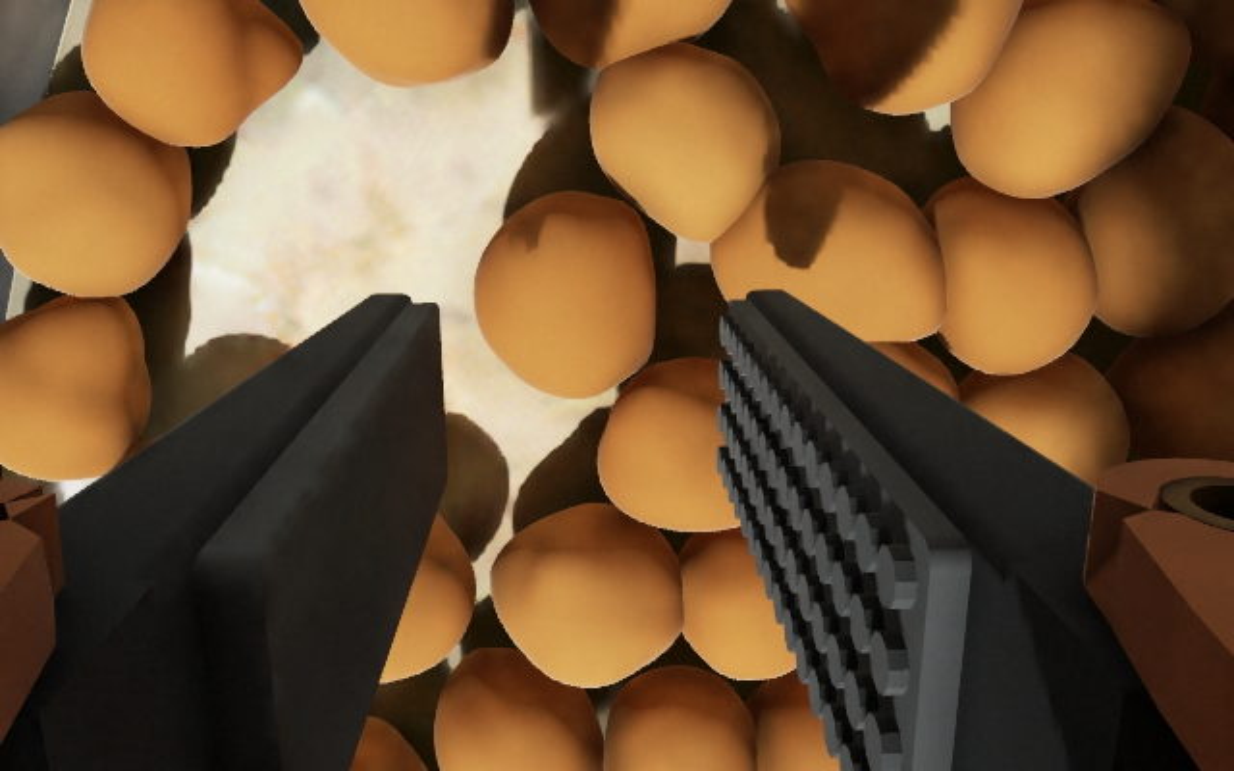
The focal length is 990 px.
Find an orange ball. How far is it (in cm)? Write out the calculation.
Position in the image: (531, 311)
Edge pixels: (563, 191), (563, 398)
Apparent size = 398 - 191 = 207 px
Real size ~ 3.0 cm
Depth = focal length * real size / apparent size = 990 * 3.0 / 207 = 14.3 cm
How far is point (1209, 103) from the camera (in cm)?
14.5
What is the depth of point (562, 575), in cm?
14.7
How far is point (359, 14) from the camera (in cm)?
12.4
